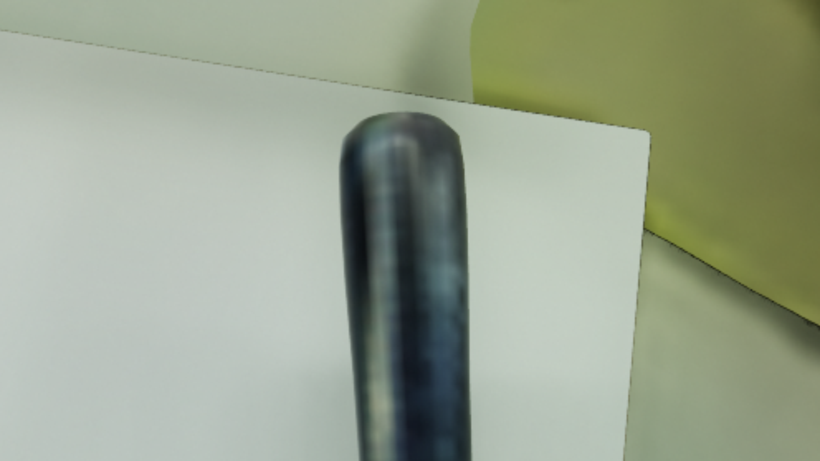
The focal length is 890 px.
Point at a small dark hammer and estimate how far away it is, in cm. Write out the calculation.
Pixel: (397, 433)
Endpoints: (349, 333), (469, 329)
Apparent size = √((469 − 349)² + (333 − 329)²) = 120 px
Real size ≈ 1.4 cm
Distance from the camera = focal length × real size ÷ apparent size = 890 × 1.4 ÷ 120 = 10.4 cm
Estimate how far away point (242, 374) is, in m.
0.154
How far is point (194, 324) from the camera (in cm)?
15.7
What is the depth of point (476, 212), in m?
0.161
